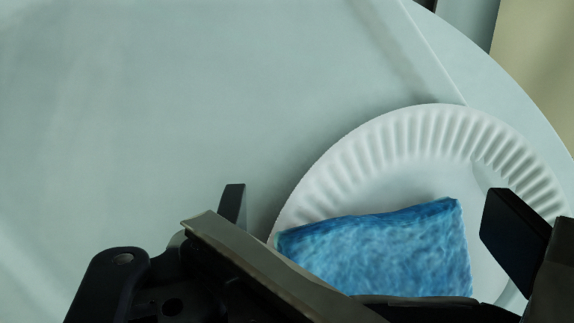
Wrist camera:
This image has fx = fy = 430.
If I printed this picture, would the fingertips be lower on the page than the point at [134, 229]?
No.

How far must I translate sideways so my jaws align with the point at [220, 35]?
64 mm to the left or so.

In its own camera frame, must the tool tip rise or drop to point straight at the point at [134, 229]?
In the picture, down.

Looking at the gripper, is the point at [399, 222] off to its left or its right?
right

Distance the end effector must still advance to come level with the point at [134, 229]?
Approximately 32 mm.

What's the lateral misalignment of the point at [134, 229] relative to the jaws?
105 mm to the left, roughly.

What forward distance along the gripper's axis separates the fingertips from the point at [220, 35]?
About 80 mm along the axis.

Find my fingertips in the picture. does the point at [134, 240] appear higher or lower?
In the picture, the point at [134, 240] appears lower than the fingertips.

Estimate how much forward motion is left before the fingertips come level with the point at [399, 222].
55 mm from the fingertips.

